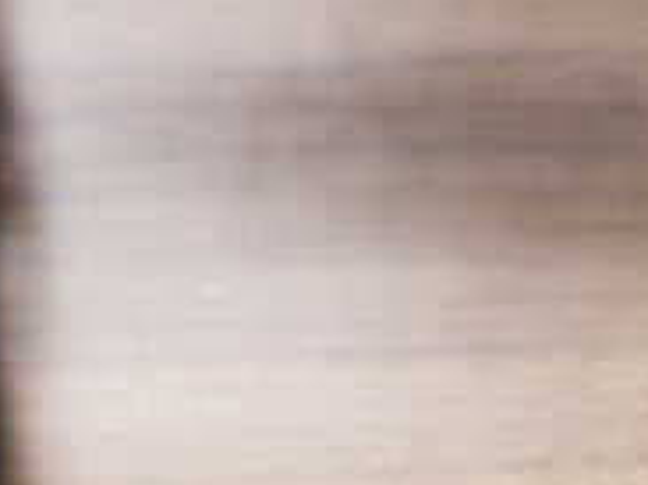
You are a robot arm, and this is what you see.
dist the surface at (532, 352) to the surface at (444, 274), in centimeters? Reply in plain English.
~1.7 cm
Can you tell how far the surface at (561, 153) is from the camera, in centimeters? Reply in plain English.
23.1 cm from the camera.
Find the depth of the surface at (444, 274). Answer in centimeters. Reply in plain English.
Maybe 23.4 cm.
